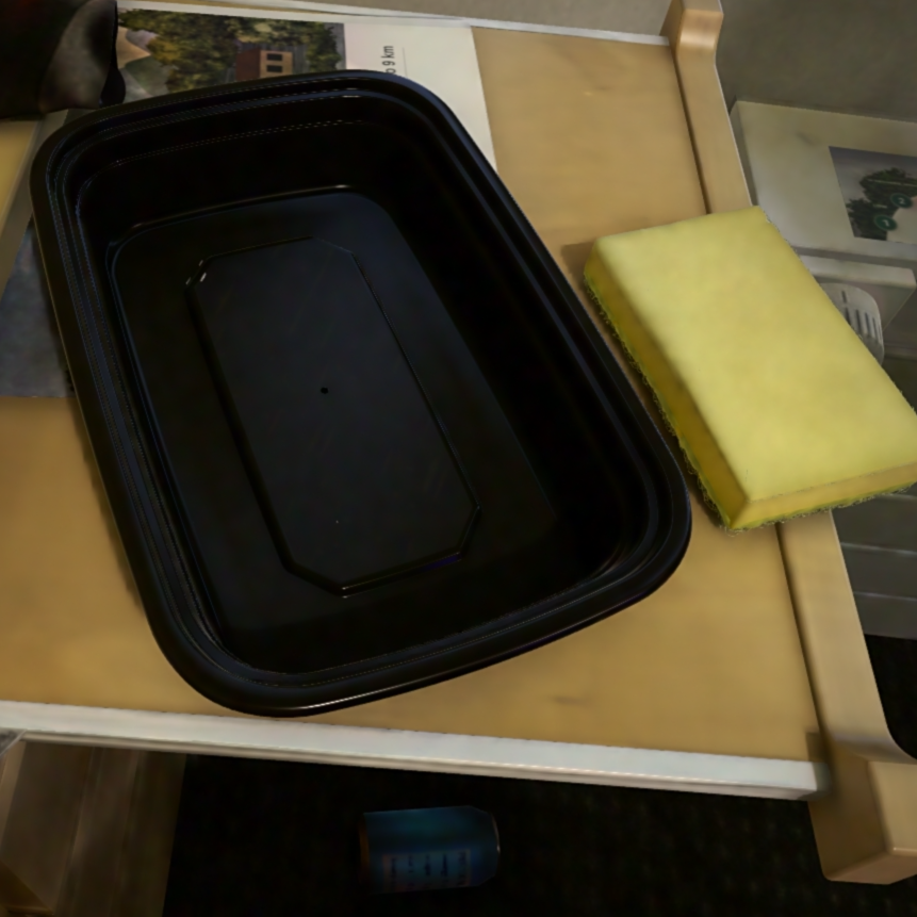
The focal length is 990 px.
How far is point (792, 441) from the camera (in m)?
0.306
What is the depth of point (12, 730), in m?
0.264
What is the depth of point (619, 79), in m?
0.451
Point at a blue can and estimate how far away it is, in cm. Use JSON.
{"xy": [394, 836], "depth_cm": 85.4}
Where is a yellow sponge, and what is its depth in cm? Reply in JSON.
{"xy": [724, 371], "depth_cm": 32.2}
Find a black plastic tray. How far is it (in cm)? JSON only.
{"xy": [343, 279], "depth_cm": 35.6}
